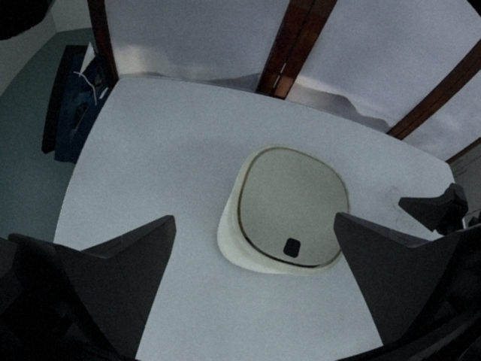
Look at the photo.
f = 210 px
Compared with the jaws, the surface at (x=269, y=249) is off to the right.
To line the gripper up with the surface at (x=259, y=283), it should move 0.8 in right and 6.8 in down.
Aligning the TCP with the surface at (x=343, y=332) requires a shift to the right.
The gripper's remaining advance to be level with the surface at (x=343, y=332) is 3.2 in.
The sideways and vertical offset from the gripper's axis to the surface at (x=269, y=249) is 0.6 in right and 2.1 in down.
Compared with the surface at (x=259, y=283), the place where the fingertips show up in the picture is higher.
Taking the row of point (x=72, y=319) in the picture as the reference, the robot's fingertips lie above it.
